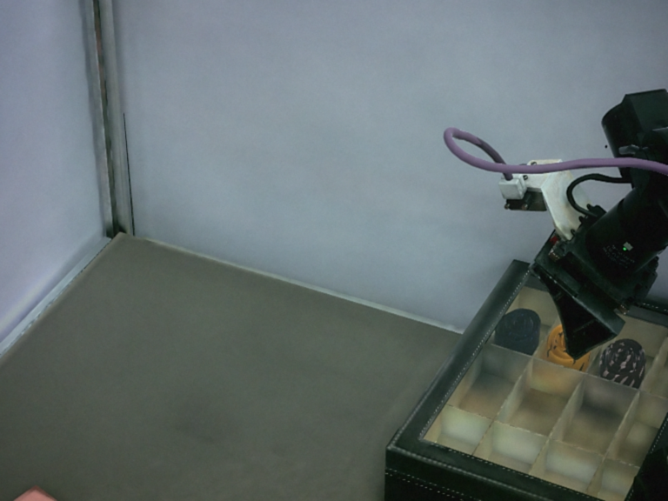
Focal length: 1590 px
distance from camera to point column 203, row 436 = 1.63 meters.
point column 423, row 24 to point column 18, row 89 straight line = 0.44 meters.
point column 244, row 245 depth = 1.90 meters.
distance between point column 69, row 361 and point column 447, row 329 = 0.43 meters.
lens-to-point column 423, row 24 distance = 1.62 meters.
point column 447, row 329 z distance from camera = 1.82 meters.
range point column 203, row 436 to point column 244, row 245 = 0.33 meters.
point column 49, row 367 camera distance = 1.71 meters.
